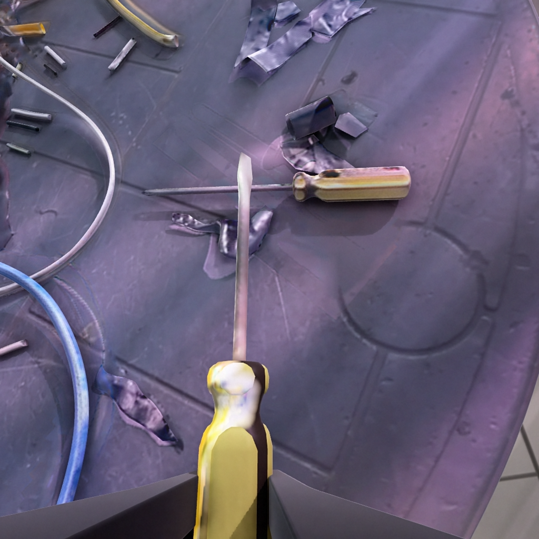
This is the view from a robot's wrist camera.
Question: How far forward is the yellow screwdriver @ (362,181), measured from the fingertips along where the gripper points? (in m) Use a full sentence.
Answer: Counting only the direction the gripper points, the yellow screwdriver @ (362,181) is ahead of the jaw tips by 0.089m.

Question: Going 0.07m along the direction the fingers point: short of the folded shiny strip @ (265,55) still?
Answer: yep

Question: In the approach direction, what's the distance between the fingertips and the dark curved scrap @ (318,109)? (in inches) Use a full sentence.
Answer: Along the tool axis, the dark curved scrap @ (318,109) sits beyond the tool tip by 4.2in.

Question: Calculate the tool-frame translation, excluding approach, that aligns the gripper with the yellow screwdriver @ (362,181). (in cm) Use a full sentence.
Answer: The in-plane displacement from the gripper axis to the yellow screwdriver @ (362,181) amounts to 6.0cm right and 11.6cm up.

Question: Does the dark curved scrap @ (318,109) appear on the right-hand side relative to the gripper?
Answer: yep

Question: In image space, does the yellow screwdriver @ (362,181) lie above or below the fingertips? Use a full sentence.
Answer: The yellow screwdriver @ (362,181) appears above the fingertips in the camera image.

